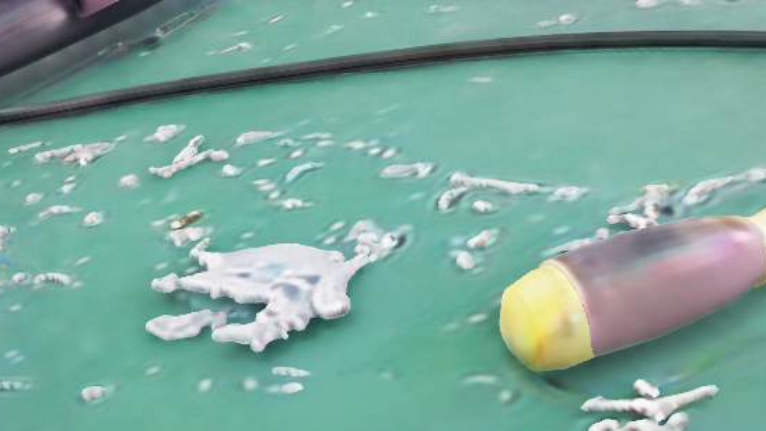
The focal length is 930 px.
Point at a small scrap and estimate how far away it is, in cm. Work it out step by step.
Pixel: (165, 332)
Edges: (147, 330), (226, 319)
Size in pixels = √((226 − 147)² + (330 − 319)²) = 80 px
Actual size ≈ 2.4 cm
Depth = focal length × actual size ÷ size in pixels = 930 × 2.4 ÷ 80 = 27.9 cm
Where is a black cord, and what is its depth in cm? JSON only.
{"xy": [210, 81], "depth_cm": 38.5}
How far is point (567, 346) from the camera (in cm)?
22.1
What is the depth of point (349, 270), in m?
0.274
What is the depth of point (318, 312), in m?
0.259
